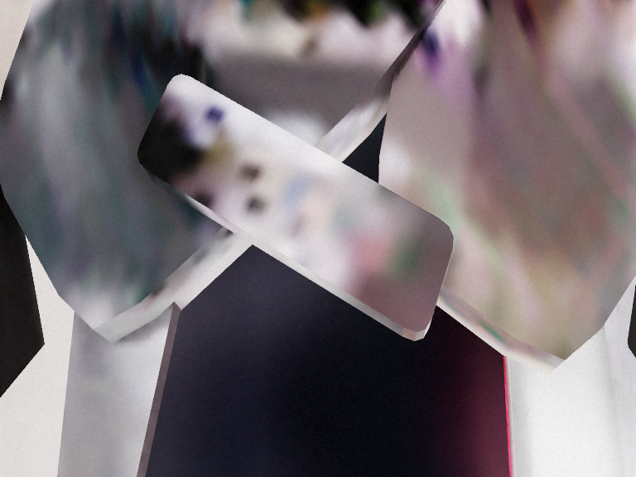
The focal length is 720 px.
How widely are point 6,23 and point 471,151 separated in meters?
0.126

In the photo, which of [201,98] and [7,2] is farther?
[7,2]

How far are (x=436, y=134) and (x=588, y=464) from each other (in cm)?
10.4

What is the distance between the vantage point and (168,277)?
7.7 cm

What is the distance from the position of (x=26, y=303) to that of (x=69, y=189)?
22mm

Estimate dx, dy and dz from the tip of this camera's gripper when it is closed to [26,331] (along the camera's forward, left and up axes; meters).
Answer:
(0.001, 0.040, -0.011)

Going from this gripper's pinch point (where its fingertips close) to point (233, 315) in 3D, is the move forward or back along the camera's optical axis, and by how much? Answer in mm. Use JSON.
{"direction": "forward", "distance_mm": 61}

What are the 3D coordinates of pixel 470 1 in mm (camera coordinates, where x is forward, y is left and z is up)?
(88, -19, 29)

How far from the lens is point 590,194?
0.252 feet

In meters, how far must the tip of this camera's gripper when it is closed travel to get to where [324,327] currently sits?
0.061

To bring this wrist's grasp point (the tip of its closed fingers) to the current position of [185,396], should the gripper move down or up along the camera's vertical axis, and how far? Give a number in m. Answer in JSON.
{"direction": "down", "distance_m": 0.032}

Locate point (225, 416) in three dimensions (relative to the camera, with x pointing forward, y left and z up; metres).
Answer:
(0.149, 0.019, -0.037)

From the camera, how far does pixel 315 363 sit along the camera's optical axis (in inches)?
5.91

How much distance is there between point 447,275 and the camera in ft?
0.251

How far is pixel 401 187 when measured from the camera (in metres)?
0.081

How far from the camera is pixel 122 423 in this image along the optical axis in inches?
3.04

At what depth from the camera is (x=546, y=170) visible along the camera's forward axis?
0.076 meters

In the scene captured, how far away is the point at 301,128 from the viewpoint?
0.267ft

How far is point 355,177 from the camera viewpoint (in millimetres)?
66

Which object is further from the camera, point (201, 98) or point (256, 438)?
point (256, 438)

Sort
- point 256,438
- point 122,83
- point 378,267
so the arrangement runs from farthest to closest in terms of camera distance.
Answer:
point 256,438 > point 122,83 > point 378,267

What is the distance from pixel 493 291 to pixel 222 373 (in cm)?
8.8

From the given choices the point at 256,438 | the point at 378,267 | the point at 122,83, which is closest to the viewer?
the point at 378,267

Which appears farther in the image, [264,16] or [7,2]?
[7,2]

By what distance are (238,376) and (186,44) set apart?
0.283ft

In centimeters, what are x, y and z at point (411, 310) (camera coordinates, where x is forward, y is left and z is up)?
(6.1, -0.8, -0.6)
